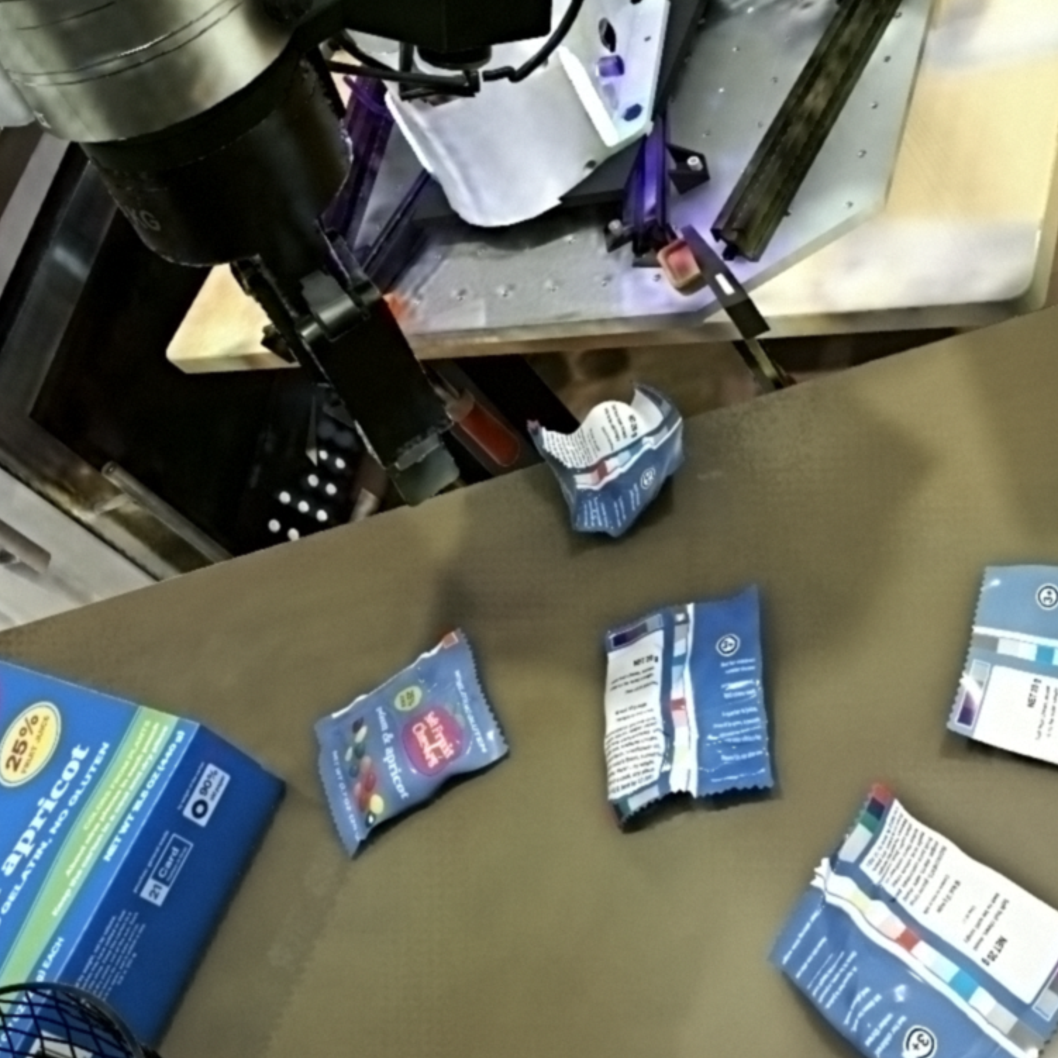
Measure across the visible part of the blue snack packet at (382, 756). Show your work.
Actual span: about 7.8 cm
Edge pixels: (326, 794), (481, 691)
Span in pixels = sqrt((481 - 326)^2 + (794 - 691)^2) = 186 px
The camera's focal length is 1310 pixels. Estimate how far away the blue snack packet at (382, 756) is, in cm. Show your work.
Depth = focal length * actual span / span in pixels = 1310 * 7.8 / 186 = 54.9 cm
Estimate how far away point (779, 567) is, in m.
0.51
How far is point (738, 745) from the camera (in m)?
0.47
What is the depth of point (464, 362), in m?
1.00
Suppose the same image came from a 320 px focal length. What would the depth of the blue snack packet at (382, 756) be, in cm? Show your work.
Depth = focal length * actual span / span in pixels = 320 * 7.8 / 186 = 13.4 cm
